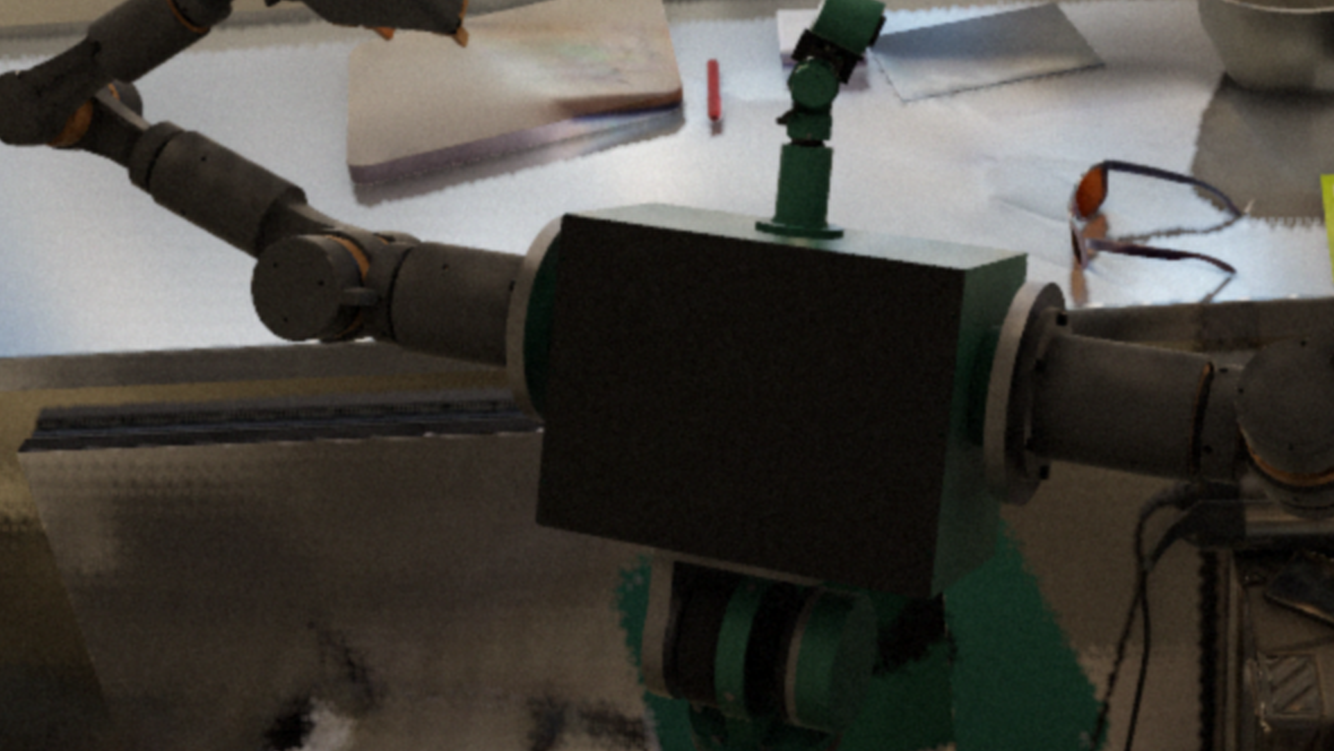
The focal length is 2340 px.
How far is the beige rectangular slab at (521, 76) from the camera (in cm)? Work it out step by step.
Physical span ~ 35.8 cm
Edges: (348, 117), (671, 41)
Apparent span = sqrt((671 - 348)**2 + (117 - 41)**2) = 332 px
Distance from the camera = focal length * physical span / apparent span = 2340 * 35.8 / 332 = 252.3 cm
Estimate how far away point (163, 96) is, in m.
2.626
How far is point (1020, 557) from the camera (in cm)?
221.0
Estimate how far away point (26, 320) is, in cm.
224.0
